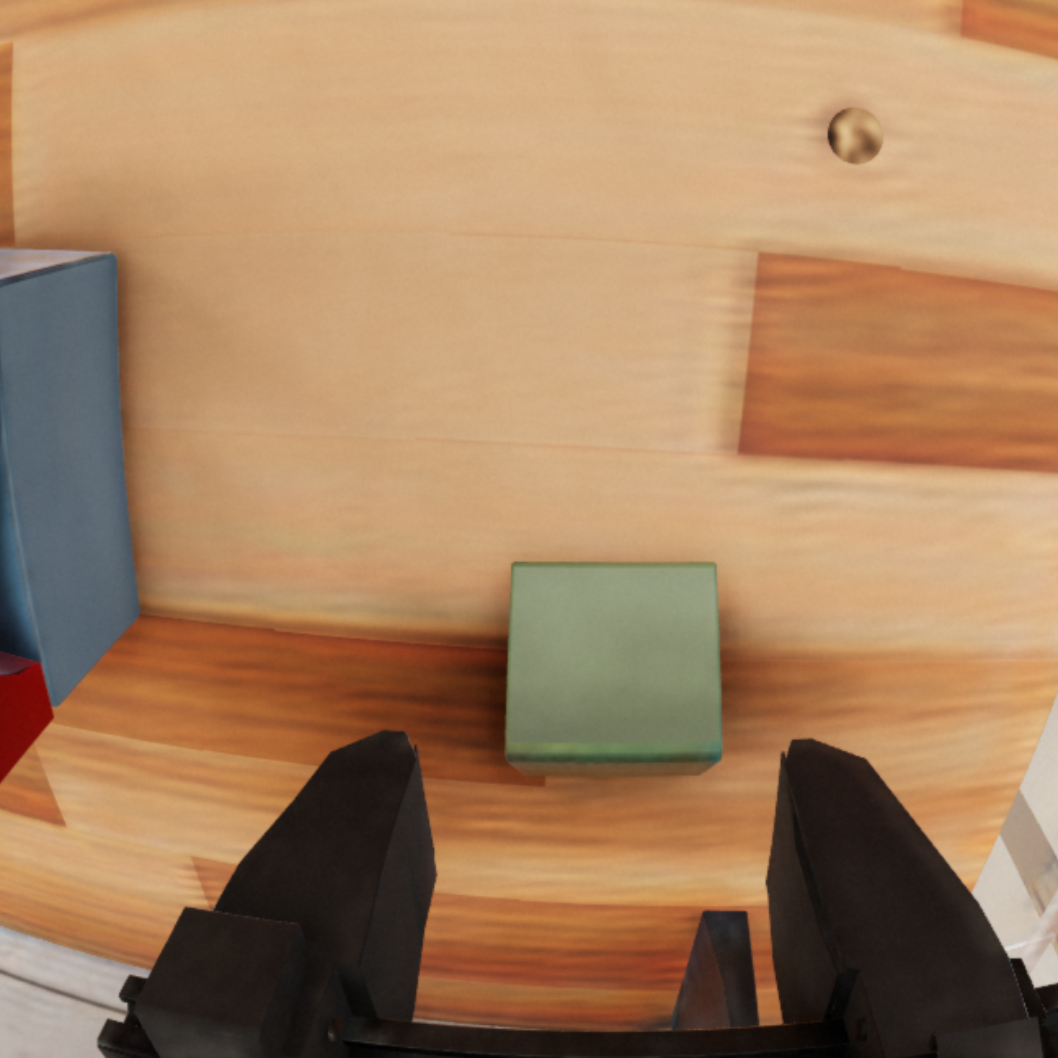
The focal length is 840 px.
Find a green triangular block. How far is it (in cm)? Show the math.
Location: (601, 665)
Edge pixels: (507, 669), (719, 669)
Size in the image = 719 − 507 = 212 px
True size ≈ 2.9 cm
Distance from the camera = focal length × true size ÷ size in the image = 840 × 2.9 ÷ 212 = 11.5 cm
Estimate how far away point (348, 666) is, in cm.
12.7
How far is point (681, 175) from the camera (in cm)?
10.1
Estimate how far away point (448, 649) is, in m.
0.126
